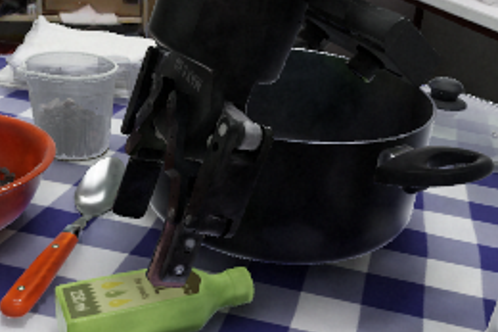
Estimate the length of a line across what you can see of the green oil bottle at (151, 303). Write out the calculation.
Real span ~ 12.2 cm
Edges: (57, 326), (252, 280)
Span in pixels = sqrt((252 - 57)**2 + (326 - 280)**2) = 200 px
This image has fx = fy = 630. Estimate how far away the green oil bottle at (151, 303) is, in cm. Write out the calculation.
Distance = focal length * real span / span in pixels = 630 * 12.2 / 200 = 38.4 cm
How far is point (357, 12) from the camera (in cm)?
34.1
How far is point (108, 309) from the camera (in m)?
0.36
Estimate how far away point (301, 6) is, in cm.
32.0
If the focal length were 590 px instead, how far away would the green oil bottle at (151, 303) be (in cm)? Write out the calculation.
Distance = focal length * real span / span in pixels = 590 * 12.2 / 200 = 36.0 cm
